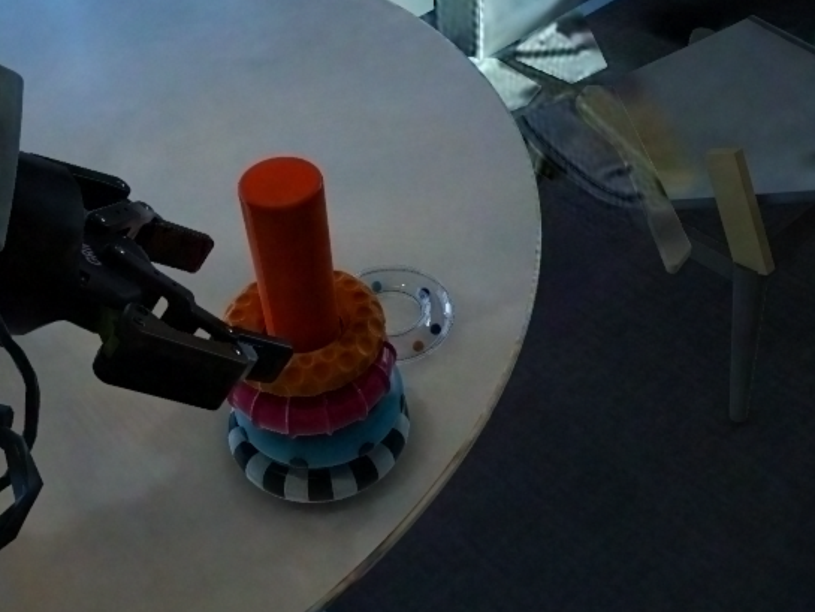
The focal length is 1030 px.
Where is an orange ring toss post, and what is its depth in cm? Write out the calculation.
Pixel: (283, 255)
Edge pixels: (253, 259), (330, 250)
Size in pixels = sqrt((330 - 253)^2 + (259 - 250)^2) = 78 px
Actual size ≈ 3.8 cm
Depth = focal length * actual size / size in pixels = 1030 * 3.8 / 78 = 50.2 cm
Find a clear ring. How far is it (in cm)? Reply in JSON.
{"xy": [383, 280], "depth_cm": 68.7}
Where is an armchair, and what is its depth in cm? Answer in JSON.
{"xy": [642, 165], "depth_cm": 167.9}
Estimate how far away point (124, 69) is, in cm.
92.8
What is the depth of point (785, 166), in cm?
176.1
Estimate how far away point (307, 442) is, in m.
0.554
